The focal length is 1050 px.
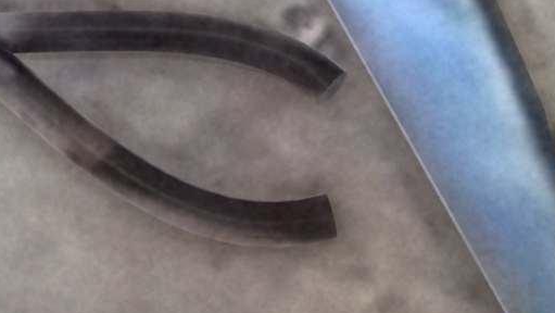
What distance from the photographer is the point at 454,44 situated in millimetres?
271

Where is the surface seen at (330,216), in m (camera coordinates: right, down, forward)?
(0.013, 0.014, 0.254)

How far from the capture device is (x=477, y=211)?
0.26 meters

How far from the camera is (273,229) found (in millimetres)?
253

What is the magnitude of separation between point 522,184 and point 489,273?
0.02m

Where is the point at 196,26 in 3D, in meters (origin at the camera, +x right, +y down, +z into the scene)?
(-0.021, -0.033, 0.269)

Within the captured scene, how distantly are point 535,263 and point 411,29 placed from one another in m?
0.07

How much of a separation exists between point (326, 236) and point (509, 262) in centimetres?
4.3

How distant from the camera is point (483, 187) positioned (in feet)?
0.85

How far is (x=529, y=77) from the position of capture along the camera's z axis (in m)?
0.27

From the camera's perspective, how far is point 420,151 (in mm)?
262

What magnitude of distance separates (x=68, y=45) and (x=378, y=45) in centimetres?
8.1

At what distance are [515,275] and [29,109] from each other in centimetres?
12.6

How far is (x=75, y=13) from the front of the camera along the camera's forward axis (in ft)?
0.89

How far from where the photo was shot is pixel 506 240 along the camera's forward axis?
0.26 m

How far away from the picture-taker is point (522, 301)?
251 mm

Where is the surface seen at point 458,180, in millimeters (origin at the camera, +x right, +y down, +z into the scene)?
(44, 6, 260)

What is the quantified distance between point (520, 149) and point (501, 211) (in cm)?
1.7
